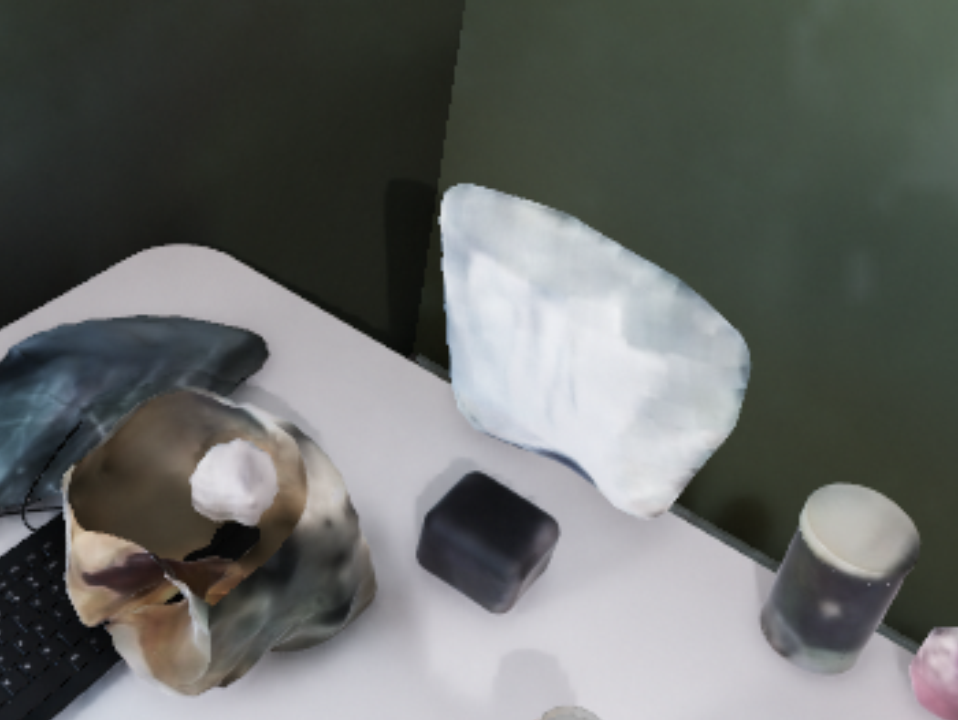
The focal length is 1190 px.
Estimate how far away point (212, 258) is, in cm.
133.6
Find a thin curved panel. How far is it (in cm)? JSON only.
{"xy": [611, 381], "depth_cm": 96.2}
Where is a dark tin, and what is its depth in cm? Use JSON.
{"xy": [817, 611], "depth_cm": 94.2}
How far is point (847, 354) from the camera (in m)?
1.65
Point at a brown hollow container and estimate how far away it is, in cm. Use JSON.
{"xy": [182, 464], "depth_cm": 101.8}
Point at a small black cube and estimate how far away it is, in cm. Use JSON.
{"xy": [474, 524], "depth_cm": 97.5}
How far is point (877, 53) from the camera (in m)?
1.43
